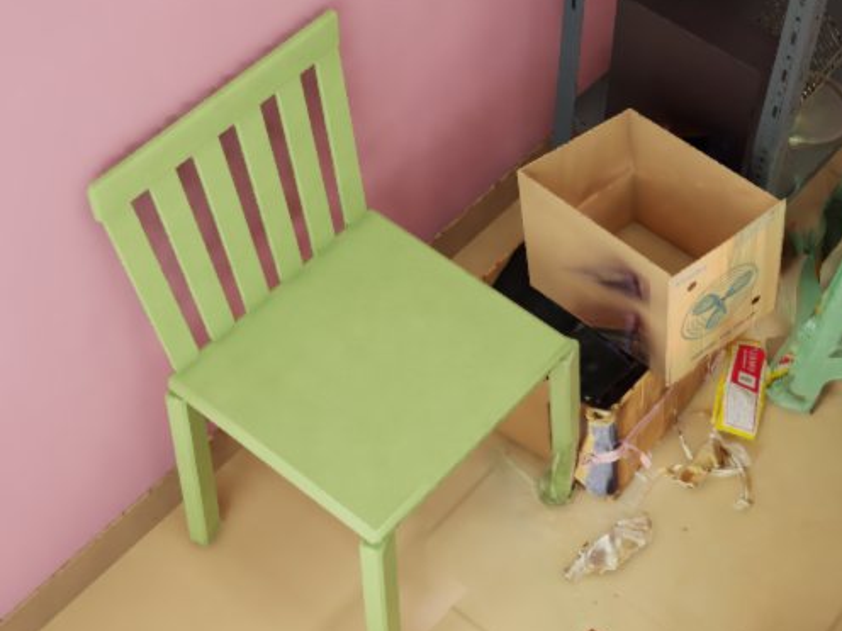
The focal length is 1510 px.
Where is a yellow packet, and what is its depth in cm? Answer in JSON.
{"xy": [735, 414], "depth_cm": 265.7}
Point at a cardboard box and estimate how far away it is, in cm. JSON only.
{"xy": [664, 223], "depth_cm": 257.3}
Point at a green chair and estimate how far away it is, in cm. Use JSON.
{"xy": [318, 379], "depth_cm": 214.1}
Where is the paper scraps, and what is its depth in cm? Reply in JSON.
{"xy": [715, 458], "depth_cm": 260.3}
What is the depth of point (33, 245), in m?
1.864
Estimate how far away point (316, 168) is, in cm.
218.9
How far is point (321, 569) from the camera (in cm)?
245.4
